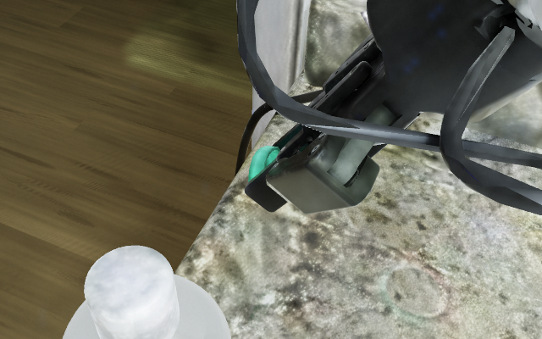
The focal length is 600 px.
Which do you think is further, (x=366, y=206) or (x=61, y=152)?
(x=61, y=152)

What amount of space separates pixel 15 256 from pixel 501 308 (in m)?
1.269

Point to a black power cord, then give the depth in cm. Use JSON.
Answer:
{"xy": [245, 137], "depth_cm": 53.4}

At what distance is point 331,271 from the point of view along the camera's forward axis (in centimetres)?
39.4

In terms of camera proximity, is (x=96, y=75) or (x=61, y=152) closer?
(x=61, y=152)

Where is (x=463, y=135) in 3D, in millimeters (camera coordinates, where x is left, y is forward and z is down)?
(-157, 489, -28)

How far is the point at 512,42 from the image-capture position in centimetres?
20.5

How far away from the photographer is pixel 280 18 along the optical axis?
0.507 m

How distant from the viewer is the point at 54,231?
1453 millimetres

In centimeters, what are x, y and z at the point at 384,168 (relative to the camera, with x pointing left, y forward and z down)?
(-8.8, 46.0, -0.1)

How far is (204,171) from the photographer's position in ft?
5.266

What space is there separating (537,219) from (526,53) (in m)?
0.257

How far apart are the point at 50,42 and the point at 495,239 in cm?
185.9

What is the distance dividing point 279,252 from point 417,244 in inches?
3.76

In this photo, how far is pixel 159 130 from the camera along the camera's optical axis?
1710 mm

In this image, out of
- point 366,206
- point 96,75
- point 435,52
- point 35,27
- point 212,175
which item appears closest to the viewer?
point 435,52

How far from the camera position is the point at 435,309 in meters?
0.377

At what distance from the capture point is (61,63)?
6.262ft
